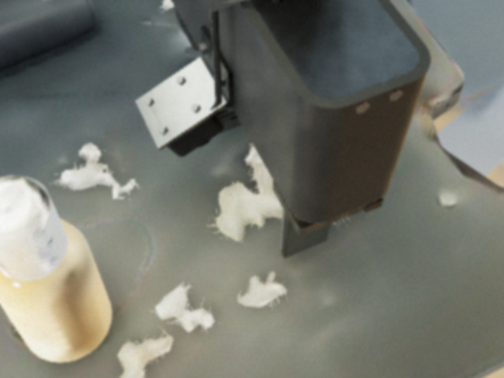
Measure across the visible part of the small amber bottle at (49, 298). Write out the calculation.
Actual span ≈ 4.0 cm
Edges: (9, 319), (99, 274)
Apparent span = sqrt((99 - 9)^2 + (319 - 274)^2) = 101 px
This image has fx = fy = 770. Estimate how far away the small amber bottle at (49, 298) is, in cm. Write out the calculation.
Depth = focal length * actual span / apparent span = 770 * 4.0 / 101 = 30.5 cm
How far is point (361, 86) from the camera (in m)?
0.23
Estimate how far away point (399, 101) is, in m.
0.24
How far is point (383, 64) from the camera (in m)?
0.24
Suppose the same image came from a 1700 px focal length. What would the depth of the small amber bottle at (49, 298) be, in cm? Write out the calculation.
Depth = focal length * actual span / apparent span = 1700 * 4.0 / 101 = 67.3 cm
